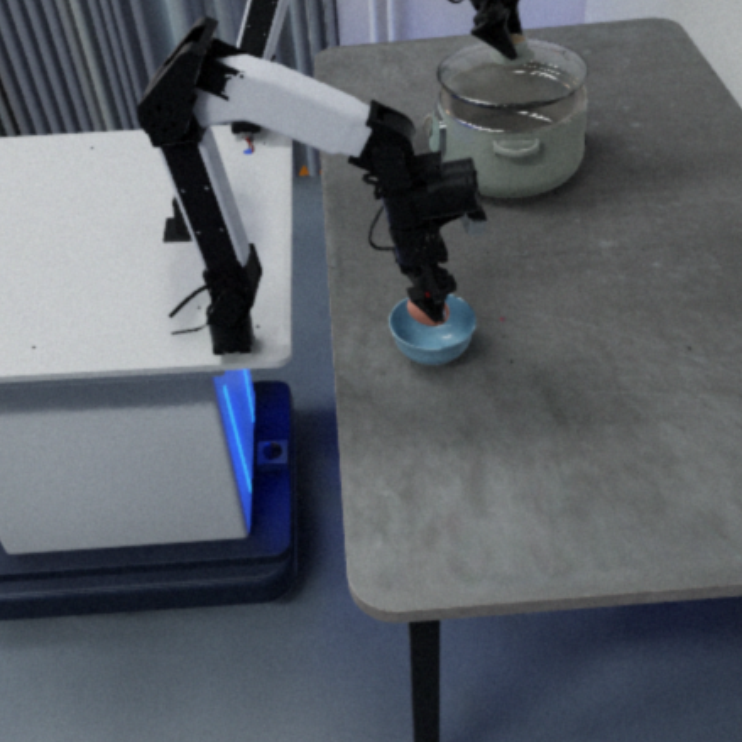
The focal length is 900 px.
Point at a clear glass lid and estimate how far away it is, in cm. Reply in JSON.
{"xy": [531, 76], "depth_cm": 136.9}
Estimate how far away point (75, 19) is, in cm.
254.5
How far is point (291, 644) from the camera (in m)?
1.80
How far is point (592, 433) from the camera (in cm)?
113.2
